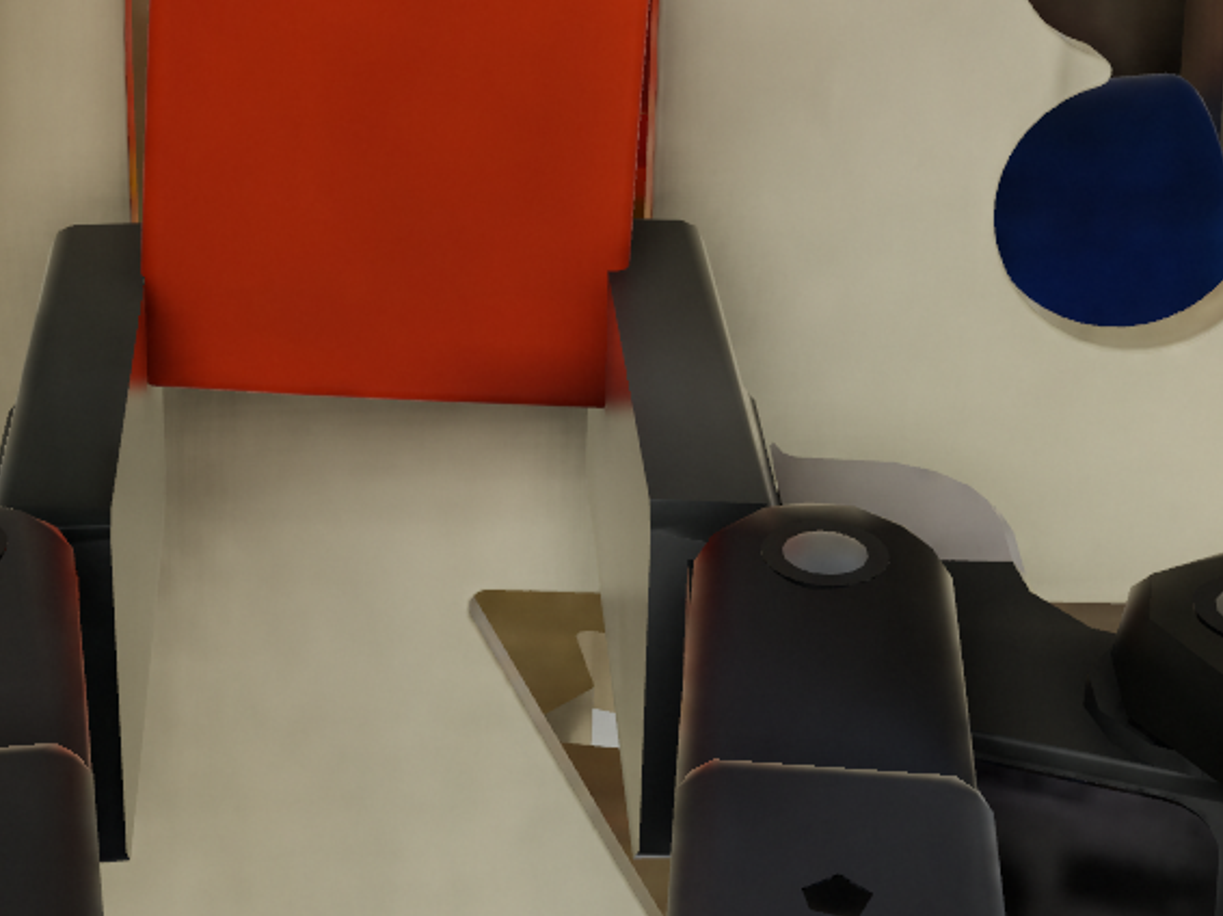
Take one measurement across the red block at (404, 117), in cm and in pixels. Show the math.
Actual size ≈ 2.9 cm
Opposite edges: (144, 103), (639, 130)
Apparent size = √((639 − 144)² + (130 − 103)²) = 496 px
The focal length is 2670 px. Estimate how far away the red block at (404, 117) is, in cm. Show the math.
Distance = focal length × actual size / apparent size = 2670 × 2.9 / 496 = 15.6 cm
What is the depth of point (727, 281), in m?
0.179
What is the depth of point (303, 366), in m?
0.158
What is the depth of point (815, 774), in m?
0.102
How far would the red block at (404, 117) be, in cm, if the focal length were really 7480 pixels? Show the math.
Distance = focal length × actual size / apparent size = 7480 × 2.9 / 496 = 43.7 cm
